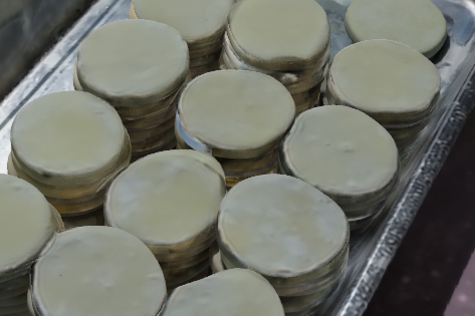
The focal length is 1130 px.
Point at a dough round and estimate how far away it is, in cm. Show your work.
Pixel: (384, 74)
Endpoints: (333, 57), (435, 103)
Span in the image = √((435 − 333)² + (103 − 57)²) = 112 px
Physical span ≈ 7.3 cm
Depth = focal length × physical span / span in the image = 1130 × 7.3 / 112 = 73.7 cm
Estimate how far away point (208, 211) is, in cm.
65.7
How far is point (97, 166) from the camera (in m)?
0.668
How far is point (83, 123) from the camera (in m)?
0.692
